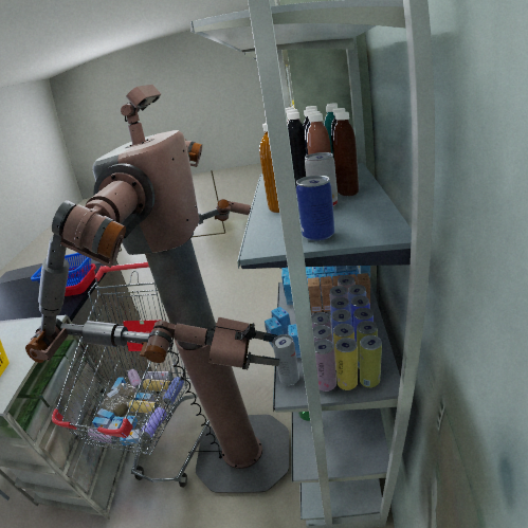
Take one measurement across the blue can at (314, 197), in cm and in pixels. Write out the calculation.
True size ≈ 12.7 cm
Endpoints: (312, 175), (320, 240)
Size in pixels = √((320 - 312)² + (240 - 175)²) = 65 px
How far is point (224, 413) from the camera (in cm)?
147.8
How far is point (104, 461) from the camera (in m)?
1.608
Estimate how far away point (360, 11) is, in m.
0.426
